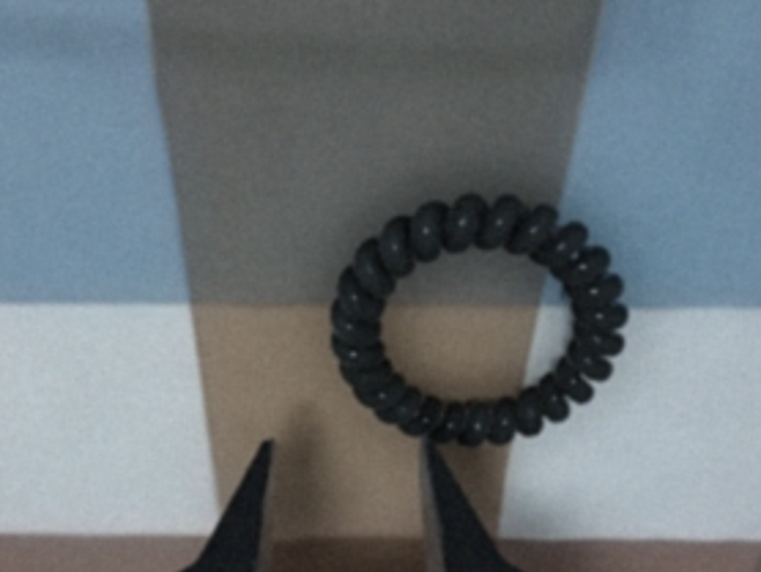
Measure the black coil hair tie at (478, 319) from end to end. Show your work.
Actual span ≈ 5.0 cm
Opposite edges: (348, 385), (610, 254)
Span in pixels = √((610 − 348)² + (385 − 254)²) = 293 px
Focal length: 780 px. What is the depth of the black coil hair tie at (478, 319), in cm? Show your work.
Depth = focal length × actual span ÷ span in pixels = 780 × 5.0 ÷ 293 = 13.3 cm
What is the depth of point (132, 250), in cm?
13.6
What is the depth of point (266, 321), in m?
0.146
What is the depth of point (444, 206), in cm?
12.5
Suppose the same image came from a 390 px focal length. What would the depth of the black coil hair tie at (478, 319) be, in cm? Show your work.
Depth = focal length × actual span ÷ span in pixels = 390 × 5.0 ÷ 293 = 6.7 cm
